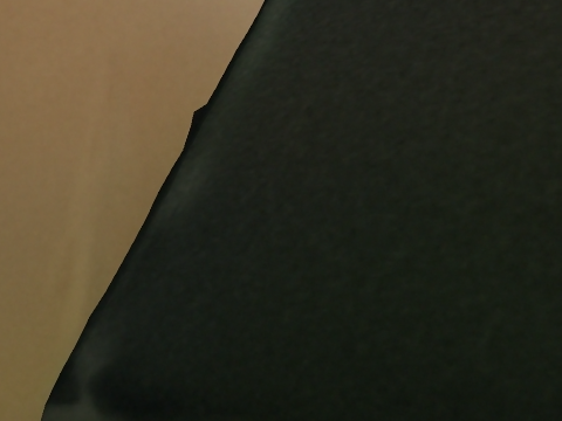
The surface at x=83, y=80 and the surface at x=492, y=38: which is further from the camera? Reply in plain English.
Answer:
In terms of distance to the camera, between the surface at x=83, y=80 and the surface at x=492, y=38 the larger belongs to the surface at x=83, y=80.
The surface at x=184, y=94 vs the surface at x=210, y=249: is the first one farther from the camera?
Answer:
yep
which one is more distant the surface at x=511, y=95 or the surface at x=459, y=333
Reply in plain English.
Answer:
In this photo, of the surface at x=511, y=95 and the surface at x=459, y=333, the more distant one is the surface at x=511, y=95.
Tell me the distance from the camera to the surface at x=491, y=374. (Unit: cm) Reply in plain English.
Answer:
Along the camera's viewing axis, the surface at x=491, y=374 is 19 cm out.
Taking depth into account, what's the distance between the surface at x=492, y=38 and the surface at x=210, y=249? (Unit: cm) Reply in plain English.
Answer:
The direct distance between the surface at x=492, y=38 and the surface at x=210, y=249 works out to 8 cm.
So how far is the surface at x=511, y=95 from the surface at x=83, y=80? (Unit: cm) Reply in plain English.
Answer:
distance from the surface at x=511, y=95 to the surface at x=83, y=80 is roughly 18 cm
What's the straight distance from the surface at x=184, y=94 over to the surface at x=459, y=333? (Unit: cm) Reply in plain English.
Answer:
distance from the surface at x=184, y=94 to the surface at x=459, y=333 is roughly 17 cm
